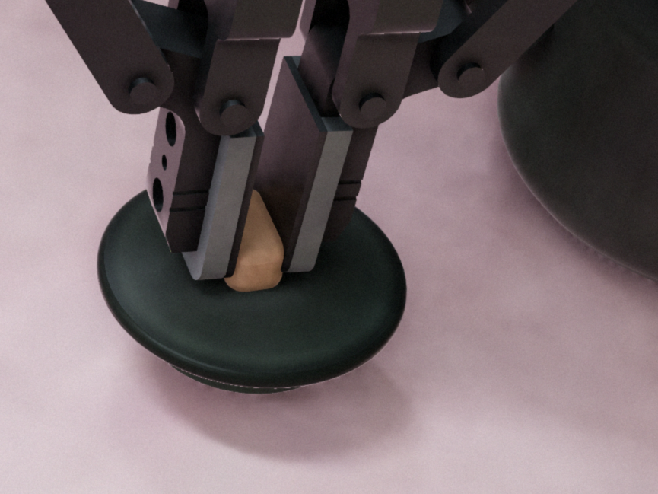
In this picture, how far from the camera is the surface at [251, 180] (metres)? Format: JSON Answer: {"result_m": 0.563}
In this picture, how far from the camera is the surface at [586, 36] (metres)? Format: JSON Answer: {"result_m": 0.635}
In this picture, how far from the camera is the surface at [484, 11] (metres)? Format: JSON Answer: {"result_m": 0.554}
In this picture, how far from the camera is the surface at [477, 91] (metres)? Format: JSON Answer: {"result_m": 0.564}
In this picture, how far from the camera is the surface at [212, 209] (metres)? Format: JSON Answer: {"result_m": 0.566}
In this picture, how far from the camera is the surface at [643, 26] (metres)? Format: JSON Answer: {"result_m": 0.628}
how far away is the surface at [230, 342] from the camera in this shot
Give it in metres. Format: JSON Answer: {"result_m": 0.575}
